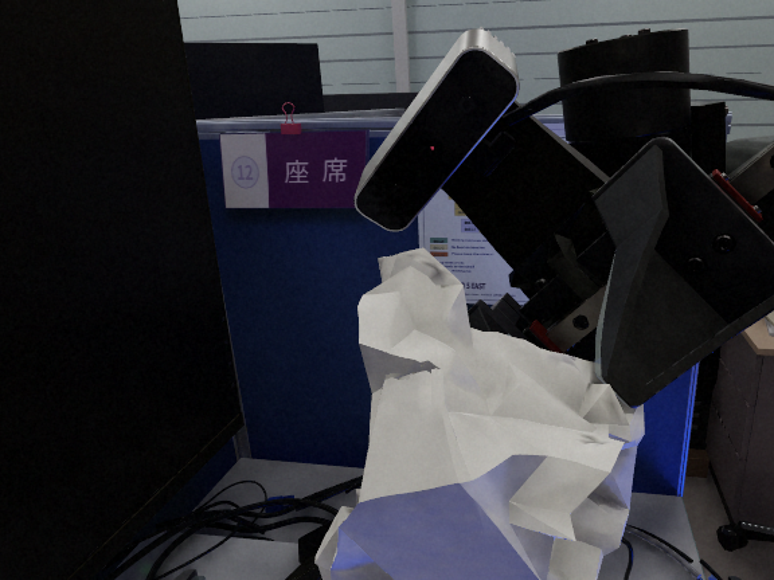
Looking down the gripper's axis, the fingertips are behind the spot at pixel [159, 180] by 31.0 cm.
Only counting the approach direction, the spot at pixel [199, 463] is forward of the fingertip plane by 29.9 cm.
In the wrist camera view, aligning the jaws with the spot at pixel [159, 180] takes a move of 22.7 cm to the left and 3.2 cm up.
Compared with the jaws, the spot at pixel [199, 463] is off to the left.
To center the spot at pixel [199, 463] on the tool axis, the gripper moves 22.7 cm to the left and 19.4 cm down.
